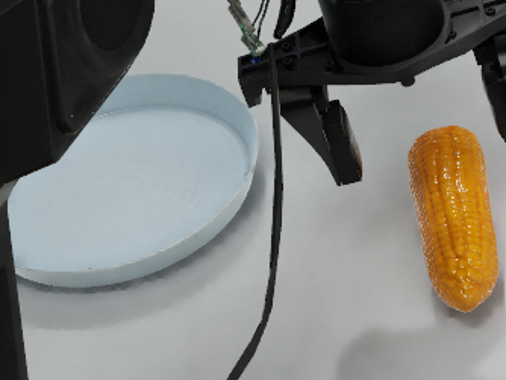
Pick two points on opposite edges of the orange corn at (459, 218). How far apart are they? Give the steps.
Real size ~ 4.2 cm
Opposite edges: (418, 224), (492, 214)
Size in pixels = sqrt((492 - 418)**2 + (224 - 214)**2) = 75 px
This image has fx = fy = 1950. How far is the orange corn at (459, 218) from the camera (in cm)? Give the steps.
Depth = focal length * real size / size in pixels = 1950 * 4.2 / 75 = 109.2 cm
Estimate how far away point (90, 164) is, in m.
1.18
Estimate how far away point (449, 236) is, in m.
1.02
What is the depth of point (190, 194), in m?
1.14
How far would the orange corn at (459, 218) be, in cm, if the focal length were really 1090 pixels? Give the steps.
Depth = focal length * real size / size in pixels = 1090 * 4.2 / 75 = 61.0 cm
